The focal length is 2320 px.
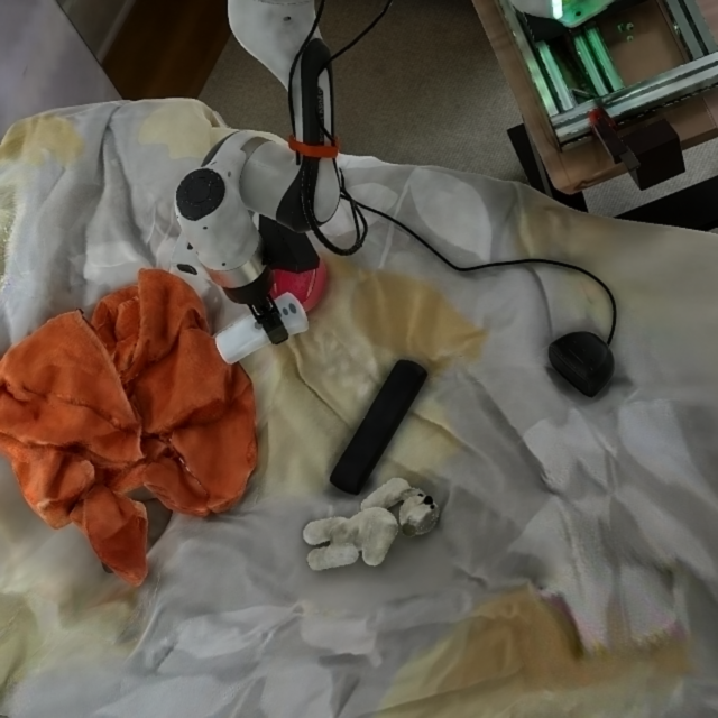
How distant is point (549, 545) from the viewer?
10.310ft

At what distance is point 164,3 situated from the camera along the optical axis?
4.724m

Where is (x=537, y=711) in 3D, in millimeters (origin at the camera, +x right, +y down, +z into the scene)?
(235, 463, 3040)

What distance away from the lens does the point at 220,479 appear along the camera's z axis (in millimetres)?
3341

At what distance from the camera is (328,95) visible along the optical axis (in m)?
2.992

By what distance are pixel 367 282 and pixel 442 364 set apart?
0.172 m

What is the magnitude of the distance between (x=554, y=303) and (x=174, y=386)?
0.564 m

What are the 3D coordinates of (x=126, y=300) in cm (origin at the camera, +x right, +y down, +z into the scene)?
(-35.1, -8.9, 349.5)

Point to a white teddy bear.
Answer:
[377,523]

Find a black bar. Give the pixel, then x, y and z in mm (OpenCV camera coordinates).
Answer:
(401, 399), at (60, 58, 3305)

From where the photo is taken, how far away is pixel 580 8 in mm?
3385

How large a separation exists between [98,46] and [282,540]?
170.4 cm

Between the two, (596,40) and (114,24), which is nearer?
(596,40)

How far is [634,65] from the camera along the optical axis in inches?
133.44

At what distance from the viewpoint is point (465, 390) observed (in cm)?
328.7

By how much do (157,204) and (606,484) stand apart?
853 mm

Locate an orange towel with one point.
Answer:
[68,434]

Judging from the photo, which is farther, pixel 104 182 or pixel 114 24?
pixel 114 24

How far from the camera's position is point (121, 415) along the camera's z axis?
10.989 ft

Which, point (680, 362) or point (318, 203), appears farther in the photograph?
point (680, 362)
